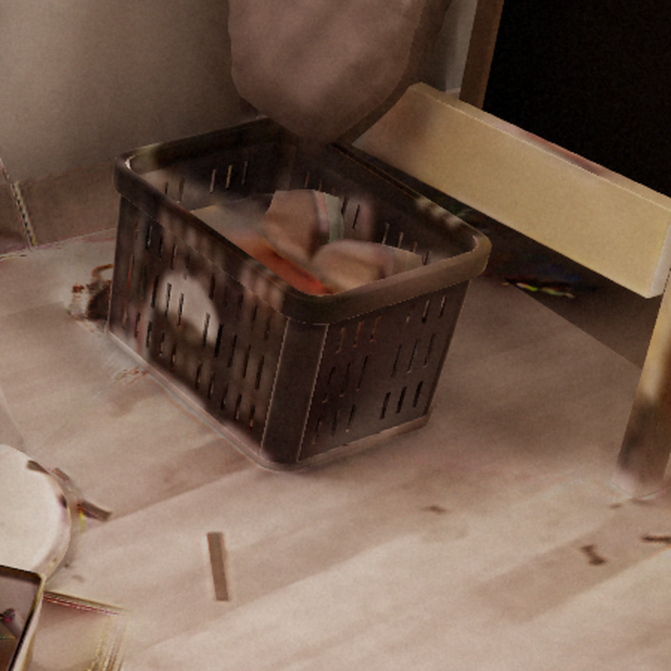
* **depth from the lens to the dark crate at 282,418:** 2.21 m
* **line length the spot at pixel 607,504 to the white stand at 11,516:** 0.77 m
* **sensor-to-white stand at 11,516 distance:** 2.01 m
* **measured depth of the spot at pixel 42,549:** 1.98 m
